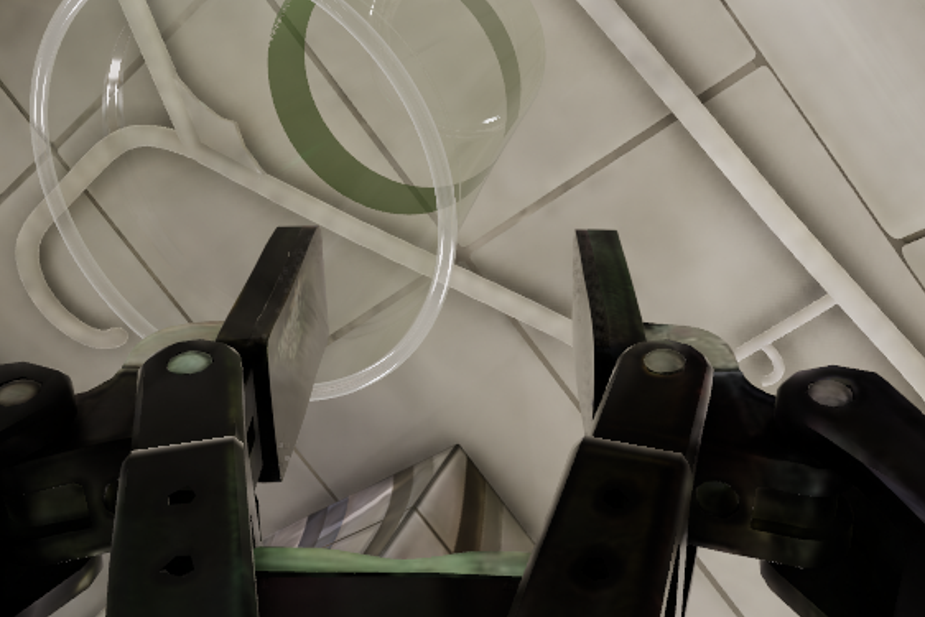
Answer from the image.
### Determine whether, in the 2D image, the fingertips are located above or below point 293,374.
above

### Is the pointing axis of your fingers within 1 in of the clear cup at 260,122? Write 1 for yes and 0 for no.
0

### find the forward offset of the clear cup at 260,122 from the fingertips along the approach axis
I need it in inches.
3.9 in

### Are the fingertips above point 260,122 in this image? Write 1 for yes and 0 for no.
0

